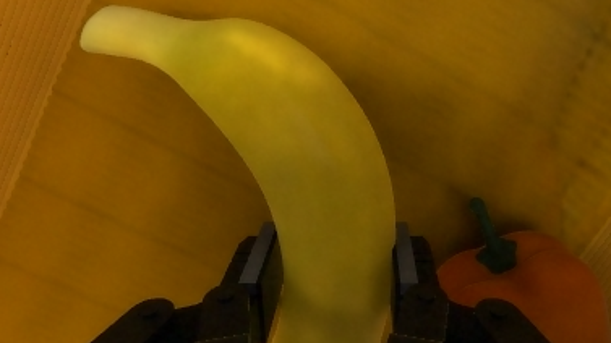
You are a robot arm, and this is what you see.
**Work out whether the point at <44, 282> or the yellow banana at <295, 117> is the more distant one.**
the point at <44, 282>

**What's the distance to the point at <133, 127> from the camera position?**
22.2cm

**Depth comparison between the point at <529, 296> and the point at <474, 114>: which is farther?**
the point at <474, 114>

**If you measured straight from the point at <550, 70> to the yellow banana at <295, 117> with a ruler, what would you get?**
13.0cm

